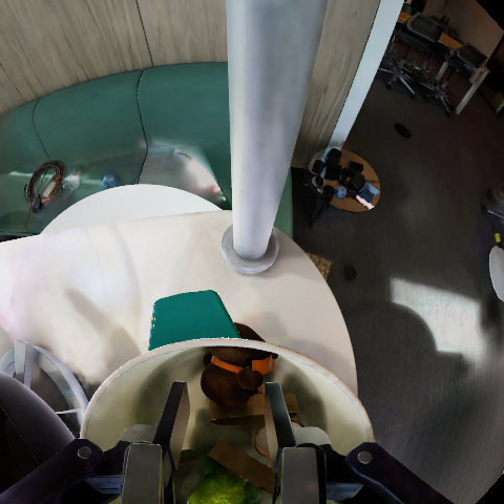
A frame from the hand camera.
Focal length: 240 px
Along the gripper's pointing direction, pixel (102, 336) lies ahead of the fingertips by 6 centimeters.
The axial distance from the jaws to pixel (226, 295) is 8 centimeters.
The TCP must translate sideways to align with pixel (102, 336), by 10 centimeters left.
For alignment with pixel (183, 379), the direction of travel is left.
